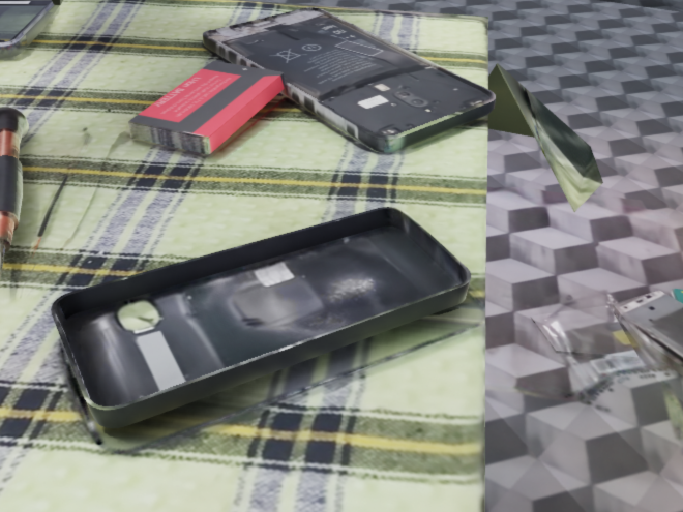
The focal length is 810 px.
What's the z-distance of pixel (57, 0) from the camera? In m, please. 0.473 m
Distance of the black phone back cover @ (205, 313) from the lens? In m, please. 0.261 m
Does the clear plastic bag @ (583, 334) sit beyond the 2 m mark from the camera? No
